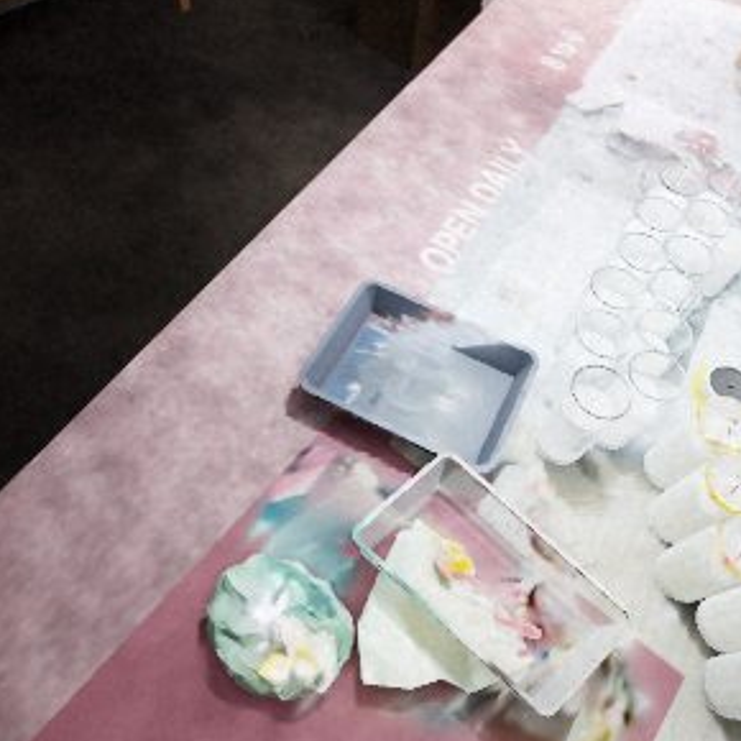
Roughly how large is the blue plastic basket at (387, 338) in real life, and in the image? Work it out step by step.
Real span ≈ 30.5 cm
Edges: (327, 332), (515, 416)
Span in the image = √((515 − 327)² + (416 − 332)²) = 206 px
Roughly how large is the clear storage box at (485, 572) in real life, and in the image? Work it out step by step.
Real span ≈ 31.5 cm
Edges: (396, 491), (592, 669)
Span in the image = √((592 − 396)² + (669 − 491)²) = 265 px
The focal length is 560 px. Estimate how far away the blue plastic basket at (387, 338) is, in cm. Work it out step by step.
Depth = focal length × real span ÷ span in the image = 560 × 30.5 ÷ 206 = 82.9 cm
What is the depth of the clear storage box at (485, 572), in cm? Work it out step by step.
Depth = focal length × real span ÷ span in the image = 560 × 31.5 ÷ 265 = 66.6 cm
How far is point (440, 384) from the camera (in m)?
0.879
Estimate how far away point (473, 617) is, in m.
0.723
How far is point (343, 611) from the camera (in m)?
0.692
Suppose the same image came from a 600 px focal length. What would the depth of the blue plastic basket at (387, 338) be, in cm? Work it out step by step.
Depth = focal length × real span ÷ span in the image = 600 × 30.5 ÷ 206 = 88.8 cm
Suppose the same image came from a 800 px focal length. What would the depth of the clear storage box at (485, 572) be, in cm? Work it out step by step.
Depth = focal length × real span ÷ span in the image = 800 × 31.5 ÷ 265 = 95.1 cm
